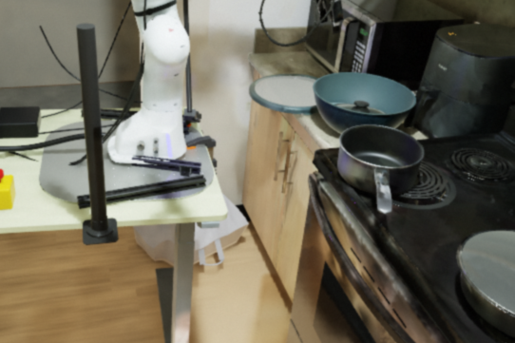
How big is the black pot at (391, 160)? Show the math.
Real size ≈ 20.7 cm
Opposite edges: (343, 131), (411, 187)
Size in pixels = √((411 − 343)² + (187 − 131)²) = 88 px
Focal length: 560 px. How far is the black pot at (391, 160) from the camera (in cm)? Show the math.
Distance from the camera = focal length × real size / size in pixels = 560 × 20.7 / 88 = 131.7 cm
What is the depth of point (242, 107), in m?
2.38
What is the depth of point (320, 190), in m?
1.48
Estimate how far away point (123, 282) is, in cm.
231.1
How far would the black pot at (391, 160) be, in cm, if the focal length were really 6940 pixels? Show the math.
Distance from the camera = focal length × real size / size in pixels = 6940 × 20.7 / 88 = 1632.5 cm
